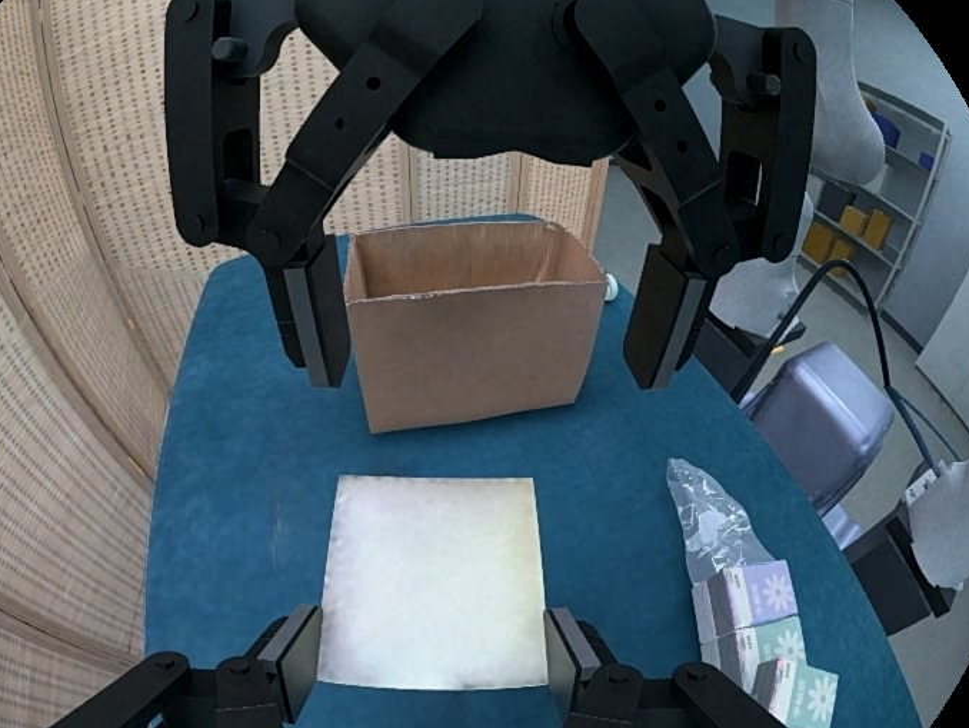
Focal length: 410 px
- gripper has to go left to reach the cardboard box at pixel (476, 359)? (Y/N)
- N
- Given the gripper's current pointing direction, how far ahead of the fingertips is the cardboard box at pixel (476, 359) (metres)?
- Approx. 0.242m.
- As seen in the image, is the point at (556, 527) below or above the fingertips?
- Above.
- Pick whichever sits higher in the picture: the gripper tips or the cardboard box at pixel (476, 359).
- The cardboard box at pixel (476, 359).
